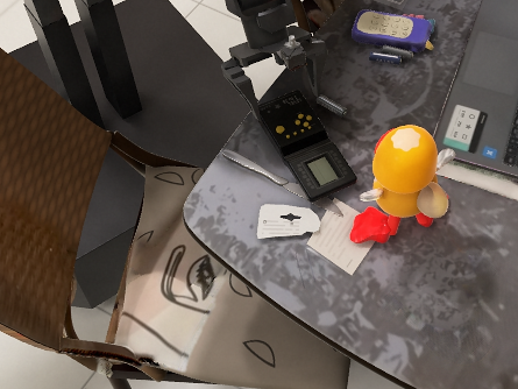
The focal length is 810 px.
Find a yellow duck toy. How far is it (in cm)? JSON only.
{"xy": [397, 192], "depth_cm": 98.0}
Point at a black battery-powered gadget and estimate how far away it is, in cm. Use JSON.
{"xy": [309, 133], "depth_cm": 116.3}
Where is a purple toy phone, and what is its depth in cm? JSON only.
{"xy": [364, 30], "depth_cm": 129.0}
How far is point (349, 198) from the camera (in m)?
1.13
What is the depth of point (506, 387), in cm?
98.1
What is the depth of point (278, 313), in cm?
128.1
